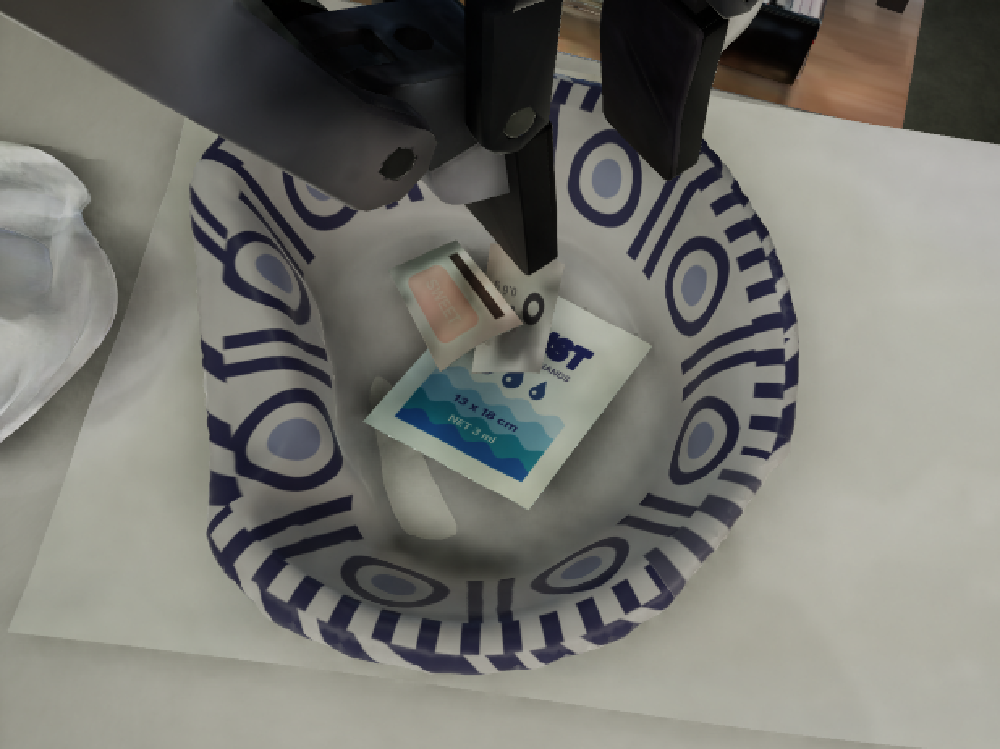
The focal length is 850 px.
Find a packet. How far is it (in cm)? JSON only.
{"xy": [440, 295], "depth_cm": 22.2}
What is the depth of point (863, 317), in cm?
24.7
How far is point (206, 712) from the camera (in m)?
0.193
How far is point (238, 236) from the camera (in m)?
0.192
